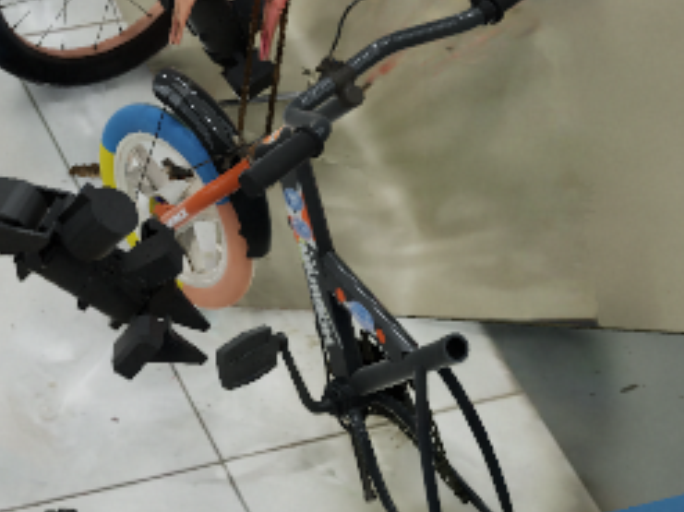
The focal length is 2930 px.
pixel (103, 383) distance to camera	347 cm
estimated depth of the small black bicycle located at (247, 178)	294 cm
true distance pixel (389, 150) to the small black bicycle located at (247, 178)	91 cm
depth excess of pixel (294, 73) over pixel (214, 164)	55 cm
pixel (621, 397) camera depth	357 cm
pixel (389, 150) camera range	384 cm
estimated depth of pixel (425, 195)	379 cm
